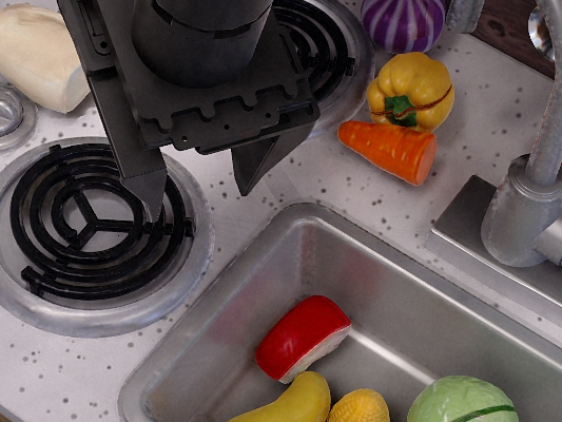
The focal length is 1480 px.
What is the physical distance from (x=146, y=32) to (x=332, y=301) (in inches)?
11.54

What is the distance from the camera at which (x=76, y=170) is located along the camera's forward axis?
846 mm

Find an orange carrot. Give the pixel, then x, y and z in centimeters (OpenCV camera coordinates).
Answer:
[415,160], at (7.8, -2.9, 85.6)

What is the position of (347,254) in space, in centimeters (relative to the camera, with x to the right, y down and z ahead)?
(3.8, 2.5, 85.9)

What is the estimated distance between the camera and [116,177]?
2.826 feet

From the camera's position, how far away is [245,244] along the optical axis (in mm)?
846

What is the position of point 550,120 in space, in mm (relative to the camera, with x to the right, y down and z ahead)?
(137, -46, 751)

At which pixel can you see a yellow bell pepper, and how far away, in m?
(406, 82), 0.866 m

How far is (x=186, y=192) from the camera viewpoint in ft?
2.80

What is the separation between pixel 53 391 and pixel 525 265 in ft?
0.88

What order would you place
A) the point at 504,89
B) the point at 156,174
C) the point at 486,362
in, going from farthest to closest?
the point at 504,89 → the point at 486,362 → the point at 156,174

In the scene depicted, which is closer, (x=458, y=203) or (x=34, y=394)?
(x=34, y=394)

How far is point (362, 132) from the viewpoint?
873mm

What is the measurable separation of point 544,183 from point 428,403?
0.448 ft

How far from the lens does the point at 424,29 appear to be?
0.91 meters

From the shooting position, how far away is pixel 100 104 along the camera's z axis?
0.67 meters

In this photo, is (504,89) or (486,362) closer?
(486,362)

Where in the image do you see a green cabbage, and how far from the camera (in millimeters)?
(453, 389), 813 millimeters

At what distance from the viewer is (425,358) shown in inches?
34.48

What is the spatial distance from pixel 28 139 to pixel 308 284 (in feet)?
0.62
